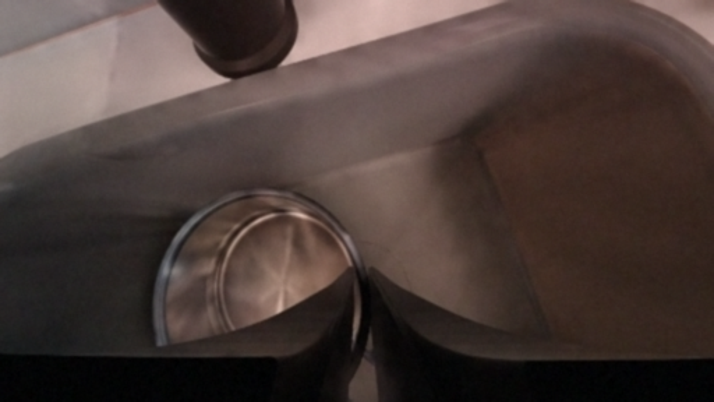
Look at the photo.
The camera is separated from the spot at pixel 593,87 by 3 inches.
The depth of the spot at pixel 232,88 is 3 inches.
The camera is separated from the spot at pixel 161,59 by 3 inches.
